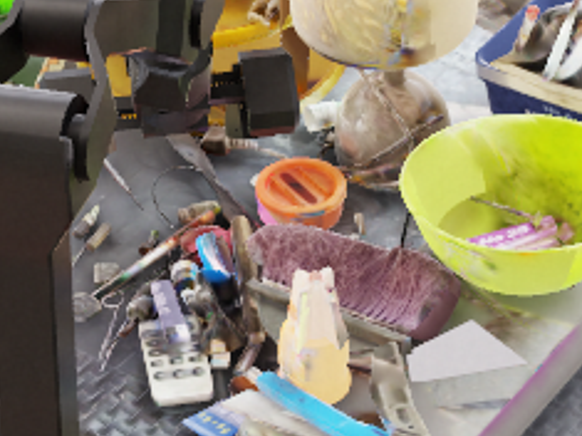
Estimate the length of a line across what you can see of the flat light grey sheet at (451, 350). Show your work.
Real size ≈ 7.0 cm
Edge pixels: (406, 358), (502, 342)
Apparent size = sqrt((502 - 406)^2 + (358 - 342)^2) = 97 px
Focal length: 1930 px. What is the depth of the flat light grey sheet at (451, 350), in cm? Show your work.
Depth = focal length * real size / apparent size = 1930 * 7.0 / 97 = 139.3 cm
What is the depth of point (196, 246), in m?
1.477
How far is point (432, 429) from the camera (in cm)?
132.7
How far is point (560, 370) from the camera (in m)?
1.402
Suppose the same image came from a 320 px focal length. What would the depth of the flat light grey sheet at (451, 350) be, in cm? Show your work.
Depth = focal length * real size / apparent size = 320 * 7.0 / 97 = 23.1 cm
